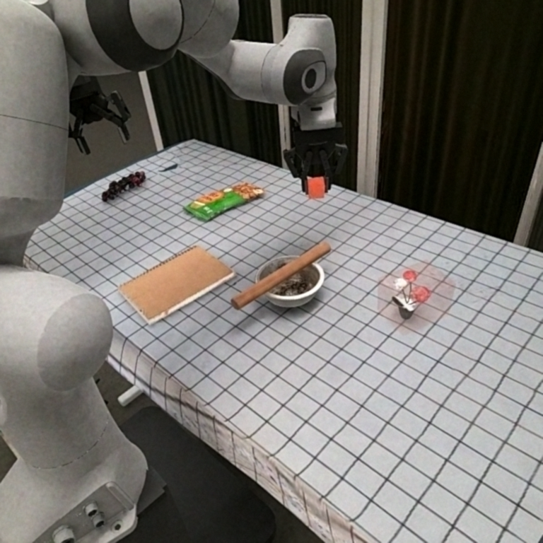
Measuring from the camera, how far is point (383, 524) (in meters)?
0.62

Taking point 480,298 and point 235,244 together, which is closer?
point 480,298

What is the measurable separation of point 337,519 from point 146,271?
0.68m

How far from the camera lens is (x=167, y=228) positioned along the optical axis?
1233mm

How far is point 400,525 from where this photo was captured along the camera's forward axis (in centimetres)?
61.3

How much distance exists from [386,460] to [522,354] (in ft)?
1.05

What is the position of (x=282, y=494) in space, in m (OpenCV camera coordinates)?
(0.016, 0.332, 0.709)

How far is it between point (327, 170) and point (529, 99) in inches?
30.60

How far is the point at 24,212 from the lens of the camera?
1.431 feet

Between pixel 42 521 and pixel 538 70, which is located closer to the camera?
pixel 42 521

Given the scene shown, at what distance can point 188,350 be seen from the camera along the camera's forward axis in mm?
887

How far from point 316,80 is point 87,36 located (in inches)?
17.78

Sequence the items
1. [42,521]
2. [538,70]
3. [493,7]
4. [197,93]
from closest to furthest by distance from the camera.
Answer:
[42,521] → [493,7] → [538,70] → [197,93]

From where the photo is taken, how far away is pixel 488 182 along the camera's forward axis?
1531mm

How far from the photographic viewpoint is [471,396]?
0.76m

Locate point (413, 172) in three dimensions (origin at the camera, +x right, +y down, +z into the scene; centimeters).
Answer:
(45.5, -31.5, 152.1)

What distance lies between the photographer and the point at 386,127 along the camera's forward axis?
1.43m
